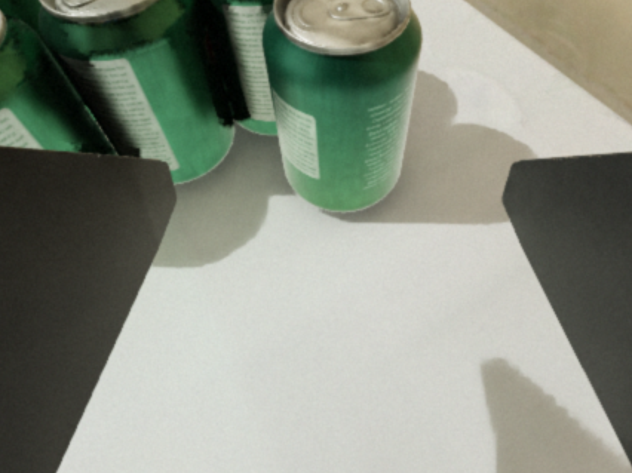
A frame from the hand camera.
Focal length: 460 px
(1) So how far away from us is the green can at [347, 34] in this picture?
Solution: 15.6 centimeters.
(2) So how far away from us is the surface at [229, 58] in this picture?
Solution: 21.6 centimeters.
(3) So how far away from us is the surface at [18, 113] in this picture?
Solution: 17.0 centimeters.
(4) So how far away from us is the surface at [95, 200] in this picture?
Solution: 7.2 centimeters.
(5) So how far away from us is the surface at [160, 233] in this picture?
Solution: 9.9 centimeters.
